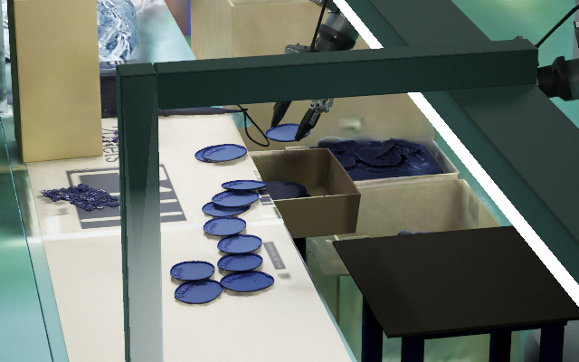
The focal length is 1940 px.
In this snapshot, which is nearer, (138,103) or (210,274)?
(138,103)

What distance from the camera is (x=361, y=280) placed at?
11.438 feet

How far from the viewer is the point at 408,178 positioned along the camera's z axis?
4.482m

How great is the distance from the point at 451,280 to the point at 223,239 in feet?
2.253

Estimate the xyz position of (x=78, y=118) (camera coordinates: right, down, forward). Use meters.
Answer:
(-0.351, -0.104, 3.217)

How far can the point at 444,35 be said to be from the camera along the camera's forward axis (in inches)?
64.23

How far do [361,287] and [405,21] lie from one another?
1819mm

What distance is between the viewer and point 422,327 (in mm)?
3312

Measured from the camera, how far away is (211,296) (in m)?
2.749

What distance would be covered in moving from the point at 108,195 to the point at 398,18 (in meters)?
1.473

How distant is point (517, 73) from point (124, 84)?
30.8cm

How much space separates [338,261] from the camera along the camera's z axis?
4.051 meters

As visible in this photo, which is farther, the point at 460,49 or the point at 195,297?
the point at 195,297

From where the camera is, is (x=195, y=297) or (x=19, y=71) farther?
(x=19, y=71)

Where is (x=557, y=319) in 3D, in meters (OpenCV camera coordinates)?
(0.463, 0.238, 3.346)

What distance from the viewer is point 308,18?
14.975ft

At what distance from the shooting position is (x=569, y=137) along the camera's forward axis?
1.410m
